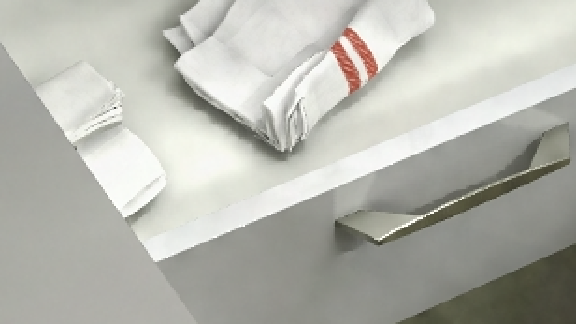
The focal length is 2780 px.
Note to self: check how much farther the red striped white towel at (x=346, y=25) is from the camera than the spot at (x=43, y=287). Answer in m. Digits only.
0.61

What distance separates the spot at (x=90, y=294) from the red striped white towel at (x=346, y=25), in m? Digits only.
0.64

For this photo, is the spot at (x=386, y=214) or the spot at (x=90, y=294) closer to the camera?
spot at (x=90, y=294)

